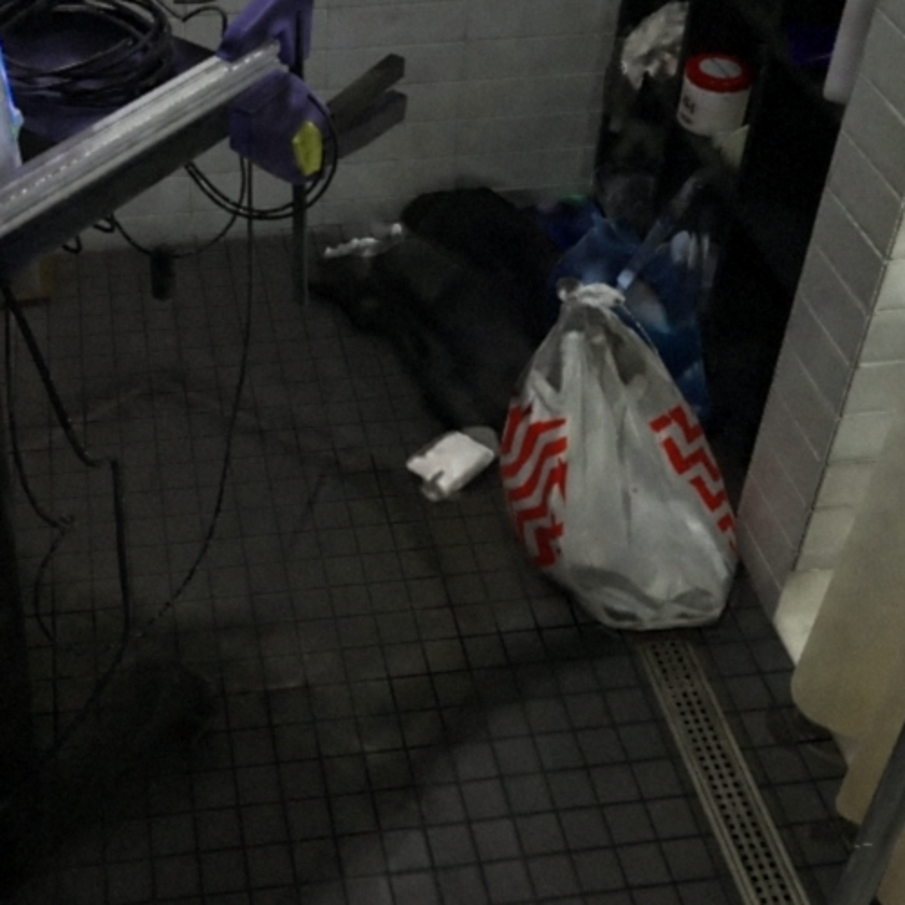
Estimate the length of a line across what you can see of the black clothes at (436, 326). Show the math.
Real span: about 17.7 cm
Opposite edges: (408, 357), (481, 280)
Span in pixels = sqrt((481 - 408)^2 + (357 - 280)^2) = 106 px
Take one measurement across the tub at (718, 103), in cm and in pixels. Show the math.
Real span: about 12.3 cm
Opposite edges: (704, 135), (724, 54)
Span in pixels = sqrt((724 - 704)^2 + (135 - 54)^2) = 83 px
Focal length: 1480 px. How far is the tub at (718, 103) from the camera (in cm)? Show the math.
Depth = focal length * real span / span in pixels = 1480 * 12.3 / 83 = 219.3 cm
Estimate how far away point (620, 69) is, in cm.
235.8
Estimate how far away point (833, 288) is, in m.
1.68
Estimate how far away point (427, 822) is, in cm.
166.4
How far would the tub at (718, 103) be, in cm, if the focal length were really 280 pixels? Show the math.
Depth = focal length * real span / span in pixels = 280 * 12.3 / 83 = 41.5 cm
